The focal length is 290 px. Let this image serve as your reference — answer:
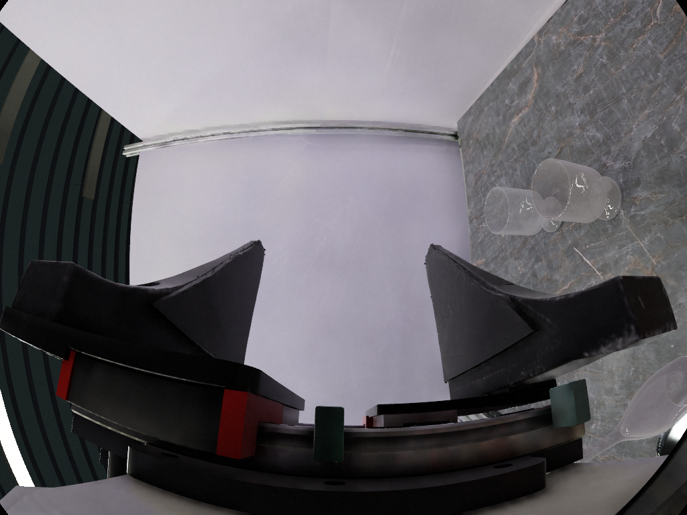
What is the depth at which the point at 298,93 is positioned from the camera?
59.7 cm

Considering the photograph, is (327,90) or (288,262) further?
(288,262)

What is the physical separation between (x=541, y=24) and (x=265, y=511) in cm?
60.5

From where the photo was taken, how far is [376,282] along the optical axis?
725mm

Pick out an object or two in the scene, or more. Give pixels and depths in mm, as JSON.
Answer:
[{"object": "clear wine glass", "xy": [565, 198], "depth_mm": 288}]

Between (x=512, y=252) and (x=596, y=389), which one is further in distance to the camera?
(x=512, y=252)

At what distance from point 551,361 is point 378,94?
2.267 feet

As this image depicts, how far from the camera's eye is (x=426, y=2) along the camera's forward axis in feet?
1.058

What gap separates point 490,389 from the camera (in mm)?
81

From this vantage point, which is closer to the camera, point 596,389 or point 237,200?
point 596,389

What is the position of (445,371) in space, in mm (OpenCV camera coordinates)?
(46, 51, 118)

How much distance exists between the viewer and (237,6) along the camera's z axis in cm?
31.8

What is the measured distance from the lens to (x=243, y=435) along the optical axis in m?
0.025

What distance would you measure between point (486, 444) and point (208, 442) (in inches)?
1.29

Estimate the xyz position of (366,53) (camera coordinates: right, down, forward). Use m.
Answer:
(0.044, -0.392, 0.464)

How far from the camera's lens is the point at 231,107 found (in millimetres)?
626

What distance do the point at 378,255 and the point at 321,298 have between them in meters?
0.178

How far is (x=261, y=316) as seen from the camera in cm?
70.4
